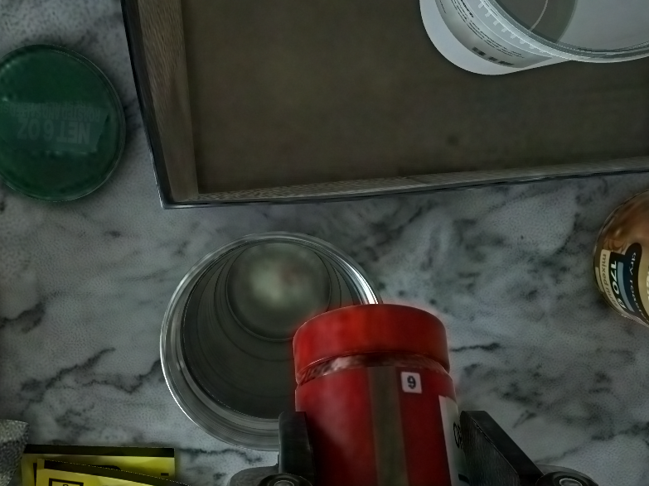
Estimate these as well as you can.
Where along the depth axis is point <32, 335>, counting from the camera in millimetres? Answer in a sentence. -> From where the picture was taken, point <32, 335> is about 371 millimetres away.
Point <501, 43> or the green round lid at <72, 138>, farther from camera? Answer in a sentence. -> In this photo, of point <501, 43> and the green round lid at <72, 138>, the more distant one is the green round lid at <72, 138>.
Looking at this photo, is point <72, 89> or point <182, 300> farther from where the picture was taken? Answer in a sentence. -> Ranking point <72, 89> and point <182, 300> by depth, the farther comes out as point <72, 89>.
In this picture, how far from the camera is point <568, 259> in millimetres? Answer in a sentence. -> The distance between the lens and point <568, 259> is 387 millimetres.
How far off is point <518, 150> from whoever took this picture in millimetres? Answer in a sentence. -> The distance from the camera to point <518, 150> is 374 millimetres.
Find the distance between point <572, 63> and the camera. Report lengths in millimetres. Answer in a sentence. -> Measured from the camera, point <572, 63> is 369 millimetres away.
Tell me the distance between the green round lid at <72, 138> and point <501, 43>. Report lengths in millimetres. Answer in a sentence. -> The Euclidean distance from the green round lid at <72, 138> to point <501, 43> measures 235 millimetres.
